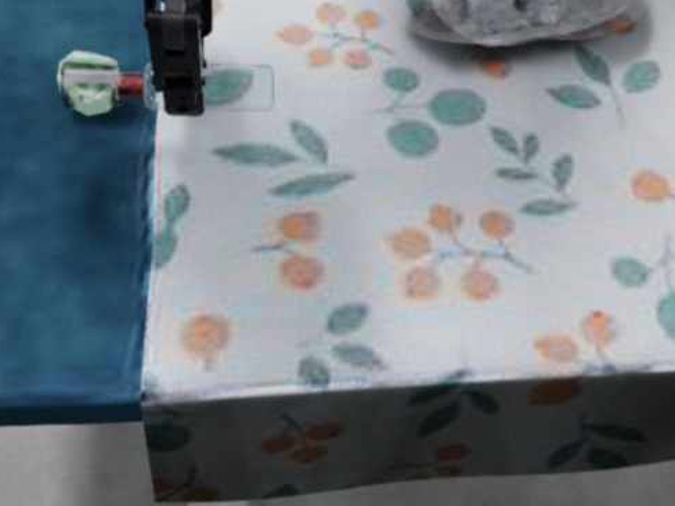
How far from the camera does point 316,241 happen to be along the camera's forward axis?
599mm

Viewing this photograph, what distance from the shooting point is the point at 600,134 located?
65.8 centimetres

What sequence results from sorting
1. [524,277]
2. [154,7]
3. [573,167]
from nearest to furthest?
[154,7] → [524,277] → [573,167]

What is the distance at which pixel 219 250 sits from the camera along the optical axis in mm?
591

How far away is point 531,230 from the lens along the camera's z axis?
2.016 feet

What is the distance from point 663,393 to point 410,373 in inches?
5.75

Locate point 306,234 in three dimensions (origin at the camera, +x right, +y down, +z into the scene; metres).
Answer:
(-0.017, -0.010, 0.602)

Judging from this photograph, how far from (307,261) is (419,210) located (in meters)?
0.074

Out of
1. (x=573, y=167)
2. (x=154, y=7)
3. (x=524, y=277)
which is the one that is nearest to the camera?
(x=154, y=7)

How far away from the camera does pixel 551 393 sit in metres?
0.577

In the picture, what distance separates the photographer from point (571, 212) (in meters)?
0.624

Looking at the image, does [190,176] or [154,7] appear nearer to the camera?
[154,7]

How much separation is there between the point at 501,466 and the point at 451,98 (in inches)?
8.86

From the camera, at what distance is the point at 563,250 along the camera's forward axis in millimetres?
608

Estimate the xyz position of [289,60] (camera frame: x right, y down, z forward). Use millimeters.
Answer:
(-30, -120, 673)

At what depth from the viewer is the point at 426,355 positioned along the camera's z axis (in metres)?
0.564

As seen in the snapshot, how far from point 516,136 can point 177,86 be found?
0.212 metres

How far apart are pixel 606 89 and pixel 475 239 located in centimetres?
15.2

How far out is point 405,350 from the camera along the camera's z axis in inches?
22.26

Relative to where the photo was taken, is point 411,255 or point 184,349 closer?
point 184,349

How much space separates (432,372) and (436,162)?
139mm

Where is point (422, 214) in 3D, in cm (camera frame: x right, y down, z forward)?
(4.8, -2.2, 61.5)

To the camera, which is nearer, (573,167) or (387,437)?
(387,437)
